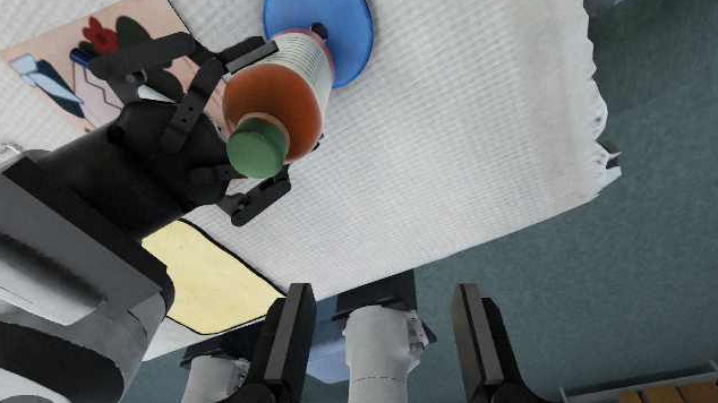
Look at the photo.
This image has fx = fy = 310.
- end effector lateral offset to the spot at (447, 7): right by 6.1 cm
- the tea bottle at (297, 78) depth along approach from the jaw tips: 13.9 cm
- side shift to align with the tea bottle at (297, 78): left by 5.5 cm
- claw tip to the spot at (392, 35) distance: 29.3 cm
